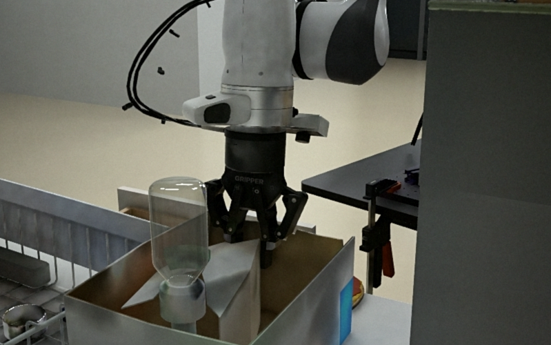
What's the z-distance of the clear bottle at (181,238) from the camera?
a. 721 millimeters
b. 475 millimeters
a
Could you estimate how much farther the white dish rack at (23,223) is from the camera than the surface at (243,52)?
a. 96 millimeters
b. 61 millimeters
c. 237 millimeters
d. 151 millimeters
c
Not the pixel distance, the real one: how far is the white dish rack at (23,223) from the clear bottle at (181,238)?
a. 451 millimeters
b. 988 millimeters
a
What is the direct line distance between the surface at (529,209) and the surface at (43,240)?
a. 3104 millimeters
b. 1592 millimeters
c. 6051 millimeters
d. 817 millimeters
d
farther from camera: the surface at (337,35) or the surface at (529,209)?
a. the surface at (529,209)
b. the surface at (337,35)
b
